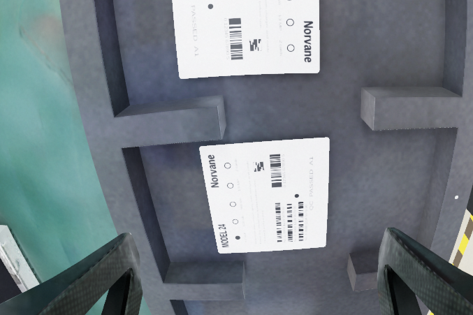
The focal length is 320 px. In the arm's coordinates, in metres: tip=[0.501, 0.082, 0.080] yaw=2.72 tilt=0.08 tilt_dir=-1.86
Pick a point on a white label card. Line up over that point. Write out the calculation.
White label card: at (249, 198)
Where the gripper would land: (257, 148)
Offset right in the image: about -0.006 m
Offset up in the image: about -0.032 m
Image right, in the arm's axes = (cos(yaw), sin(yaw)) = (cos(2.72), sin(2.72)) = (-0.912, 0.409)
Image up, in the arm's axes = (-sin(yaw), cos(yaw)) = (-0.409, -0.912)
Move = offset right * image right + offset up * image up = -0.006 * (-0.912, 0.409) + (-0.032) * (-0.409, -0.912) = (0.019, 0.027) m
New position = tip + move = (0.501, 0.082) + (0.019, 0.027) = (0.520, 0.109) m
Length of the move = sqrt(0.019^2 + 0.027^2) = 0.033 m
Lined up already (within 0.02 m)? 0.033 >= 0.02, so no
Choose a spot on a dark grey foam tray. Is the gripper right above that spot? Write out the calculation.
Dark grey foam tray: at (298, 308)
Where the gripper would land: (257, 148)
Offset right in the image: about 0.029 m
Offset up in the image: about -0.141 m
Image right, in the arm's axes = (cos(yaw), sin(yaw)) = (cos(2.72), sin(2.72)) = (-0.912, 0.409)
Image up, in the arm's axes = (-sin(yaw), cos(yaw)) = (-0.409, -0.912)
Move = offset right * image right + offset up * image up = 0.029 * (-0.912, 0.409) + (-0.141) * (-0.409, -0.912) = (0.031, 0.140) m
New position = tip + move = (0.501, 0.082) + (0.031, 0.140) = (0.532, 0.222) m
Length of the move = sqrt(0.031^2 + 0.140^2) = 0.143 m
Lined up (within 0.02 m)? 0.143 >= 0.02, so no
